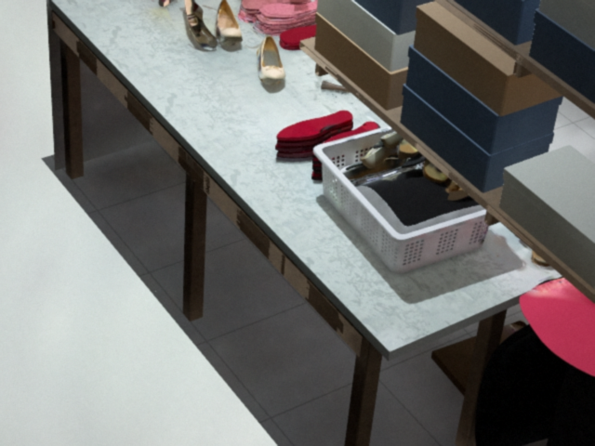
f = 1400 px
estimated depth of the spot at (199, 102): 4.17 m
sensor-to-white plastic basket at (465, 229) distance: 3.63 m
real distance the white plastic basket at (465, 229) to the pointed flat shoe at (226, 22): 1.29 m
